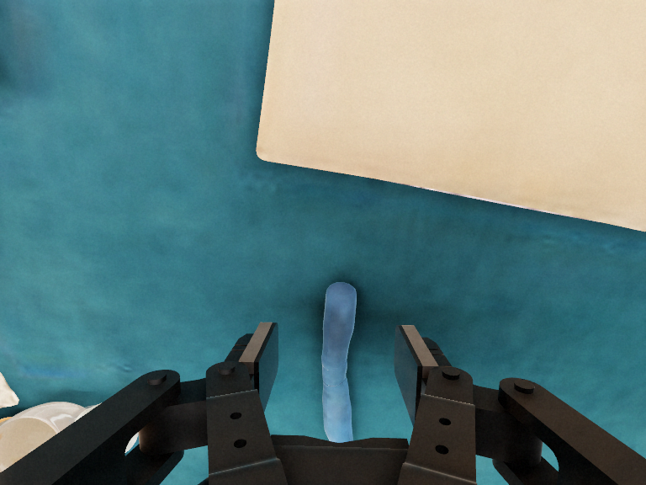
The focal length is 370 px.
Taking depth into account, the spot at pixel <128, 354> and the spot at pixel <84, 326> are 3 centimeters apart.
Compared with the spot at pixel <286, 137>, the spot at pixel <84, 326> is farther from the lens by 5 centimeters.
Of the two, the spot at pixel <133, 89> and the spot at pixel <128, 354>, the one nearest the camera is the spot at pixel <133, 89>.
For the spot at pixel <203, 374> versus the spot at pixel <378, 439>, closer to the camera is the spot at pixel <378, 439>.
Measured in 3D, the distance from the spot at pixel <69, 455> to the spot at pixel <133, 89> is 14 centimeters.
Relative to the camera, the spot at pixel <69, 455> sits at a depth of 7 centimeters.
